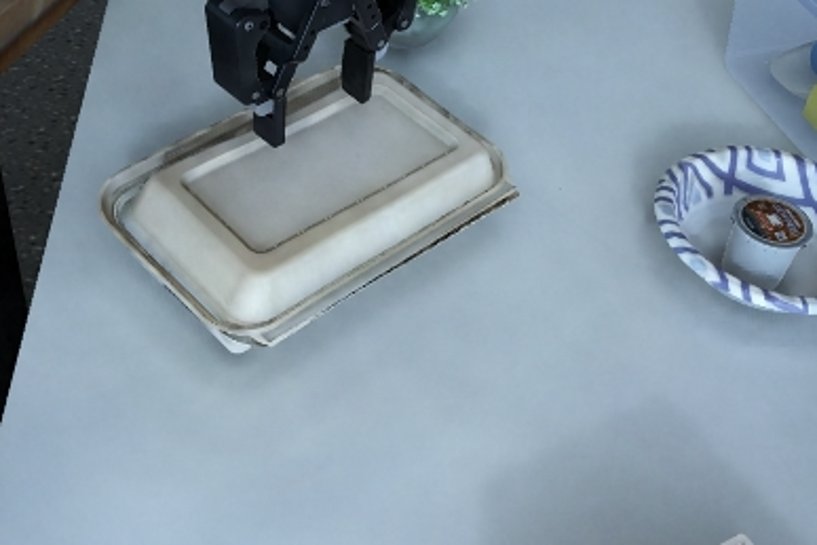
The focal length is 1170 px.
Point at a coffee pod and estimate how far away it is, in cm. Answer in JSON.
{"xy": [756, 241], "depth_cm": 70.8}
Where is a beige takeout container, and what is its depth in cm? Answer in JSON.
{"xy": [300, 227], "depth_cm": 66.9}
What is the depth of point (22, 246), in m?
1.746
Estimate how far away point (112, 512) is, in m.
0.601
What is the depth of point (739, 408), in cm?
67.4
